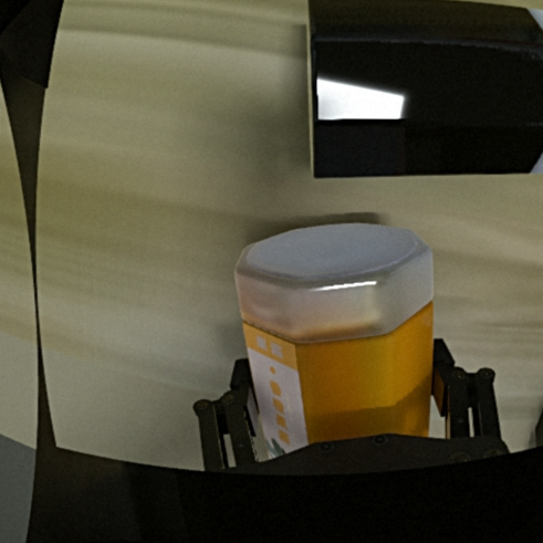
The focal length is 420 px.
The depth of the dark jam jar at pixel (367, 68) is 12.0 centimetres.
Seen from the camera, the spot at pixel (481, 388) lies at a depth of 13.5 centimetres.
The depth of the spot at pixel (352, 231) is 16.9 centimetres.
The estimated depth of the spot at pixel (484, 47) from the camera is 11.4 centimetres.
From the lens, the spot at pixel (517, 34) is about 11.4 centimetres away.
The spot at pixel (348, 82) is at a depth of 12.2 centimetres.
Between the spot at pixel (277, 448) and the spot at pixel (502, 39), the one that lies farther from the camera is the spot at pixel (277, 448).
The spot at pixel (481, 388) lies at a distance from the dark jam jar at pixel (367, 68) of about 11.7 centimetres.
